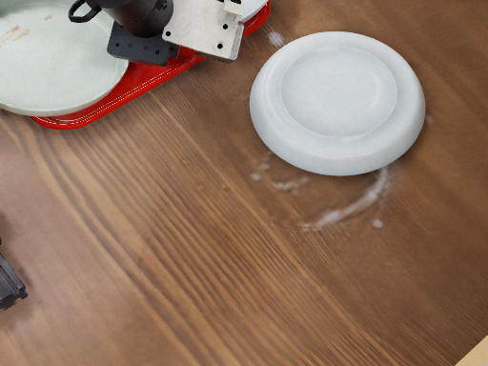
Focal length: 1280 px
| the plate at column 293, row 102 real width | 0.18 m. |
